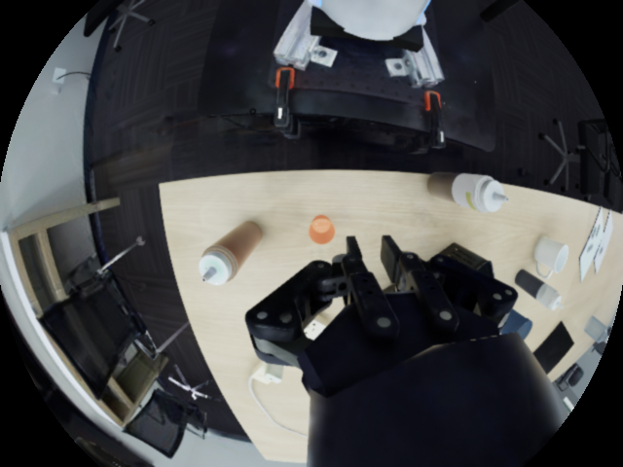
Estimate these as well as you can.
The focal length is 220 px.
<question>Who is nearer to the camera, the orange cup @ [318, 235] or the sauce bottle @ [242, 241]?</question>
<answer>The sauce bottle, by the look of it.</answer>
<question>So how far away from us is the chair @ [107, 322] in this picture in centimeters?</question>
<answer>The camera is 67.7 cm from the chair @ [107, 322].</answer>
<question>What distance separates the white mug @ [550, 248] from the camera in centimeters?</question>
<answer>Looks like 31.0 cm.</answer>
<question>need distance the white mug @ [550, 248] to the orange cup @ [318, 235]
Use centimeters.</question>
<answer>60.1 cm</answer>
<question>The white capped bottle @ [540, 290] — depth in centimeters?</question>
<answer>I'd say 29.5 cm.</answer>
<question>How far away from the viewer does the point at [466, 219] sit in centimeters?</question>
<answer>Roughly 35.8 cm from the viewpoint.</answer>
